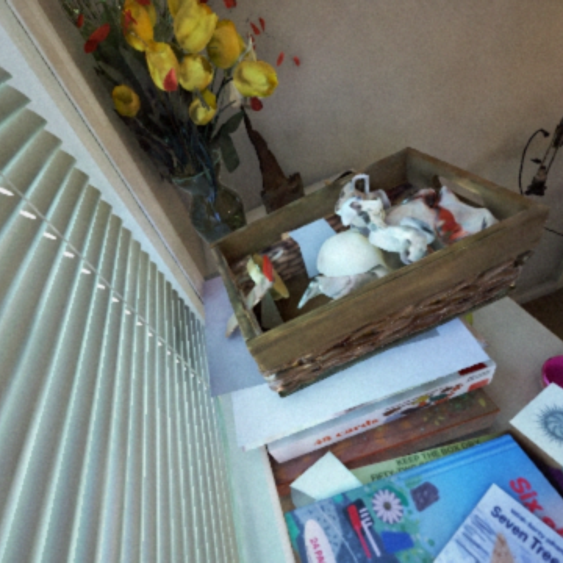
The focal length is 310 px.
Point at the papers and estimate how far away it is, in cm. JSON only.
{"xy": [269, 408], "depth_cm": 36.6}
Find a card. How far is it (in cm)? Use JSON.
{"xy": [554, 429], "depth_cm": 26.4}
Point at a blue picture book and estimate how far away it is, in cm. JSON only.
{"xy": [385, 524], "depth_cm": 31.2}
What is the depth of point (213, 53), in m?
0.431
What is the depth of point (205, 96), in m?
0.460
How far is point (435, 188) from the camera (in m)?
0.395
